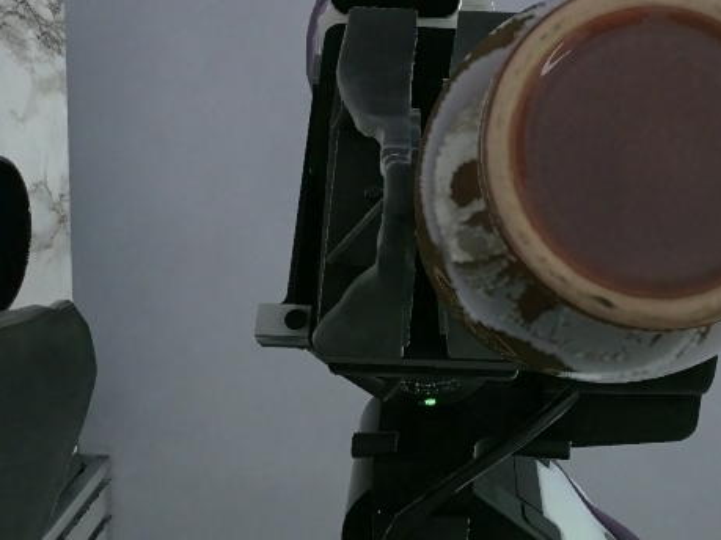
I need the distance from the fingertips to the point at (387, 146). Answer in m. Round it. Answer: 0.10
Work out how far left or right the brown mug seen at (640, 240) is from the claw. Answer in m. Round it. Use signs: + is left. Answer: -0.02
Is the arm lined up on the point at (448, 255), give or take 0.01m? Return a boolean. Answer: false
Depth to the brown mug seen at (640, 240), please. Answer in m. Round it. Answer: 0.11
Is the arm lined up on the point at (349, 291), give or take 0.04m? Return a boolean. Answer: false
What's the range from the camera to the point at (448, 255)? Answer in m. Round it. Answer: 0.14
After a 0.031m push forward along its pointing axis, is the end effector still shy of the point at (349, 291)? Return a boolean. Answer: true
